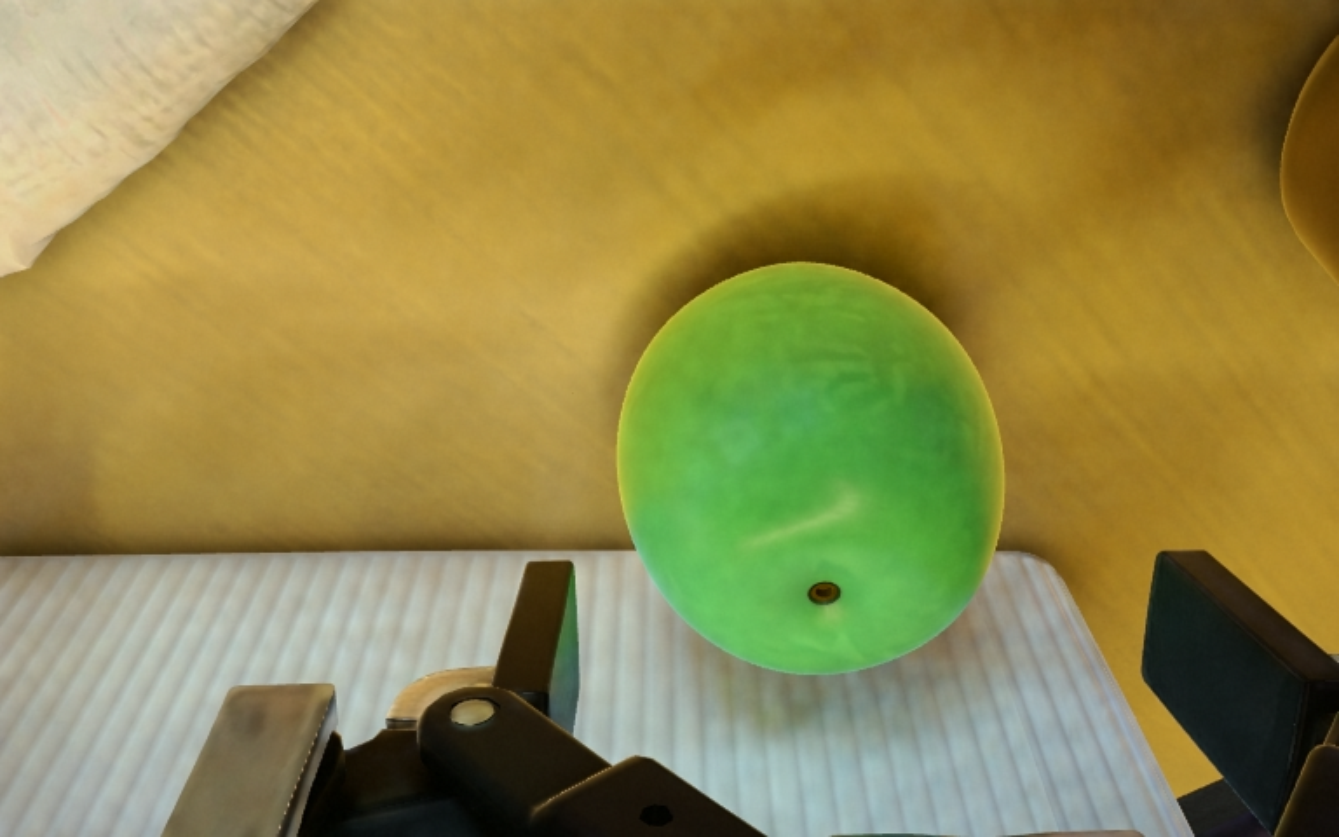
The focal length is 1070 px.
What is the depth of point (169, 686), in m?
0.24
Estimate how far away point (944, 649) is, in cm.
24.9
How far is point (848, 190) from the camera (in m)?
0.22
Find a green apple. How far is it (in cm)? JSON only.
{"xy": [794, 382], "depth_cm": 18.5}
